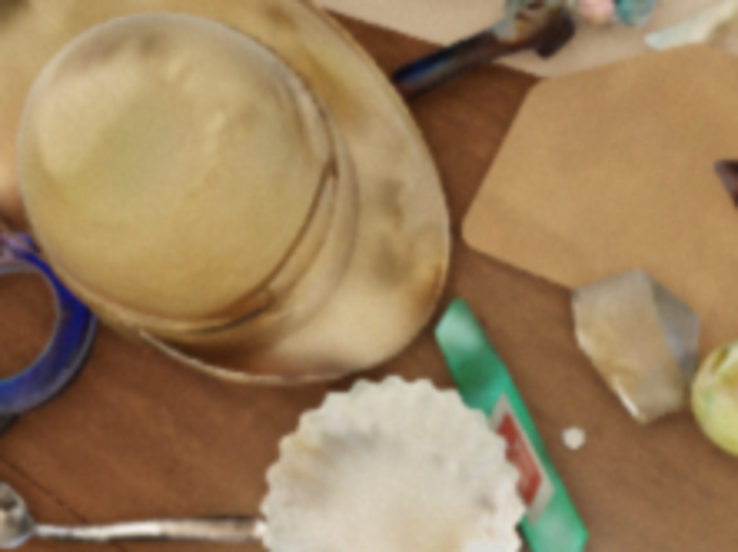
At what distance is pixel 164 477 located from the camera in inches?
30.91

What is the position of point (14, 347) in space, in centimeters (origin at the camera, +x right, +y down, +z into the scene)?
(-22.5, 4.5, 82.1)

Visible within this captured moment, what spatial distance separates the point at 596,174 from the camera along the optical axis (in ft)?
2.56

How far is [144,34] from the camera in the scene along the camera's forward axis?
72.5cm

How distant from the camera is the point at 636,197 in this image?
77.5cm

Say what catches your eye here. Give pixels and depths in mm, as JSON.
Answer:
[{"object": "tan hat", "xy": [287, 261], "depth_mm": 728}, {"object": "green small pack", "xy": [483, 384], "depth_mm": 754}]

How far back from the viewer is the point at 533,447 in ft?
2.43

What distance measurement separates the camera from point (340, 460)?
756 mm

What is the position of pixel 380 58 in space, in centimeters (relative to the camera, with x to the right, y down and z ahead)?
(0.8, -14.2, 83.0)

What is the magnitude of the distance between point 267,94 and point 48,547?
0.30m

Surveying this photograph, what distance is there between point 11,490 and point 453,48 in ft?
1.25

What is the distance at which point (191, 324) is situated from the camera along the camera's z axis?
2.430ft

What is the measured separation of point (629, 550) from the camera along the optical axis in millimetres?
732
